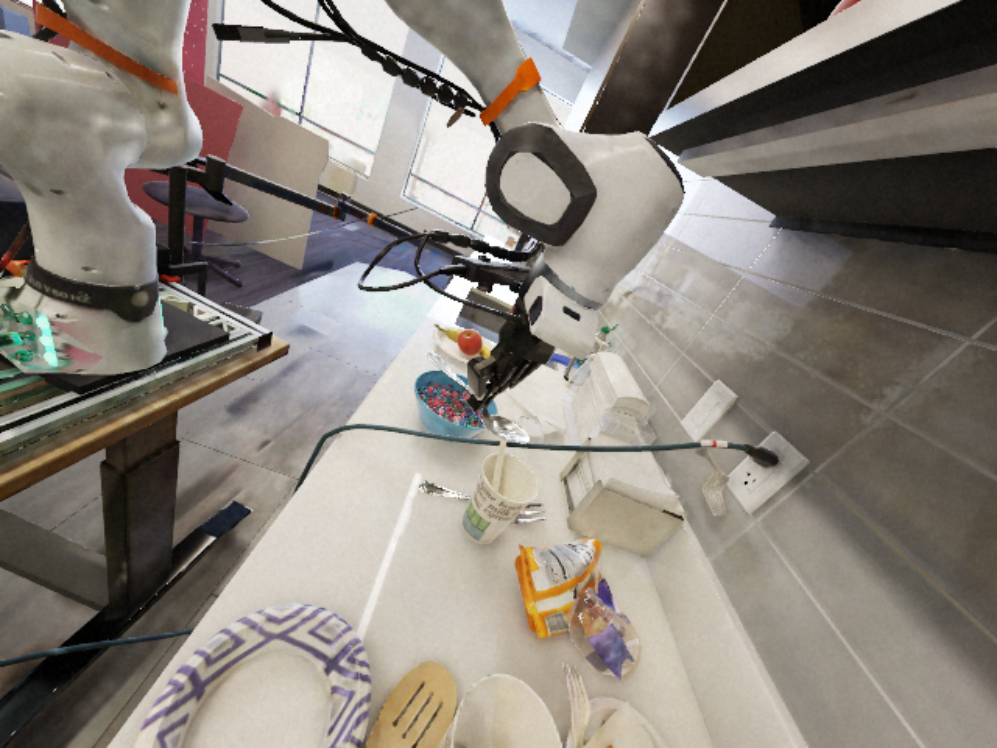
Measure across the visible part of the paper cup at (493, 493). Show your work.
Physical span: about 13.2 cm
Edges: (461, 527), (524, 463)
Span in the image = sqrt((524 - 461)^2 + (527 - 463)^2) = 90 px
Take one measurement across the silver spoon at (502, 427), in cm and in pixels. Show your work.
Physical span: about 7.5 cm
Edges: (483, 415), (527, 442)
Span in the image = sqrt((527 - 483)^2 + (442 - 415)^2) = 52 px
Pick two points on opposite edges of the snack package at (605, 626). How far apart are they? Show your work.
Physical span: about 8.1 cm
Edges: (575, 645), (625, 615)
Span in the image = sqrt((625 - 575)^2 + (645 - 615)^2) = 58 px
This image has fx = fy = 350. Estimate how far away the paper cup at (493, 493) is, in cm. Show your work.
Distance from the camera = focal length * physical span / span in the image = 350 * 13.2 / 90 = 51.3 cm
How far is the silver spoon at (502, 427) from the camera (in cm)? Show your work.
Distance from the camera = focal length * physical span / span in the image = 350 * 7.5 / 52 = 50.5 cm
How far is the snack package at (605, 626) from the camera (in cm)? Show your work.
Distance from the camera = focal length * physical span / span in the image = 350 * 8.1 / 58 = 48.9 cm
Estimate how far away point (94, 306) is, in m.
0.47
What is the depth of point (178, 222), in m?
0.76
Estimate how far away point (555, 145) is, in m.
0.30
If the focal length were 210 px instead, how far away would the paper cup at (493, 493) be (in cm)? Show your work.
Distance from the camera = focal length * physical span / span in the image = 210 * 13.2 / 90 = 30.8 cm
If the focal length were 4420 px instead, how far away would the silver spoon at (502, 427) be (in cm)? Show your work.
Distance from the camera = focal length * physical span / span in the image = 4420 * 7.5 / 52 = 637.5 cm
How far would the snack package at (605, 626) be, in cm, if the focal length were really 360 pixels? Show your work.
Distance from the camera = focal length * physical span / span in the image = 360 * 8.1 / 58 = 50.3 cm
